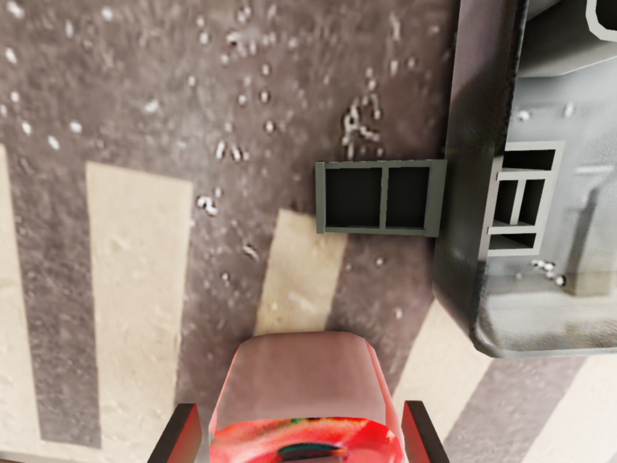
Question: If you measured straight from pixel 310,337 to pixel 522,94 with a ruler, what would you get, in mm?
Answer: 117 millimetres

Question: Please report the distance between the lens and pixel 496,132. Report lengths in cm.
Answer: 6.1 centimetres

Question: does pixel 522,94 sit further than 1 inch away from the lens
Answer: yep

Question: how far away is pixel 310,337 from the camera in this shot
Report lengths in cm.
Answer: 11.1 centimetres

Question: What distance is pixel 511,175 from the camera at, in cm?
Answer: 6.3 centimetres

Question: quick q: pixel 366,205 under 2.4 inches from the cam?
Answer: nope

